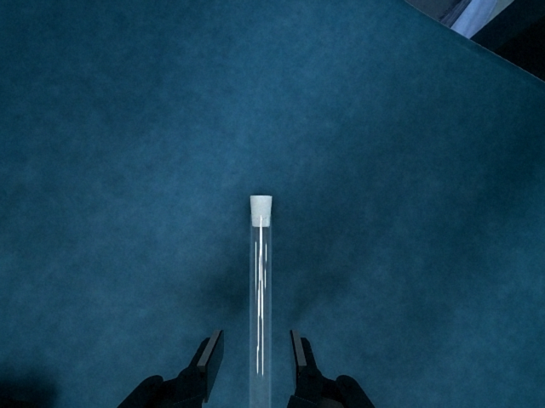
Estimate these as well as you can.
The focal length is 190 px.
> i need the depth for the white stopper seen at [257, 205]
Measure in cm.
16.4 cm.
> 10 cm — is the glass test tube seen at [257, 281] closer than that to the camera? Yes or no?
No.
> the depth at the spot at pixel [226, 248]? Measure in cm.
18.2 cm.
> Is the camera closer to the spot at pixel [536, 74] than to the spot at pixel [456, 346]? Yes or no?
No.
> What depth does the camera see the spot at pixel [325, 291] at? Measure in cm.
18.2 cm.
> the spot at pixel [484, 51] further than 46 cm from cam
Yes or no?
No.
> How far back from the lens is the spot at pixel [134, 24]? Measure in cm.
18.7 cm.
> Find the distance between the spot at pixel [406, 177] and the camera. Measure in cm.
18.5 cm.
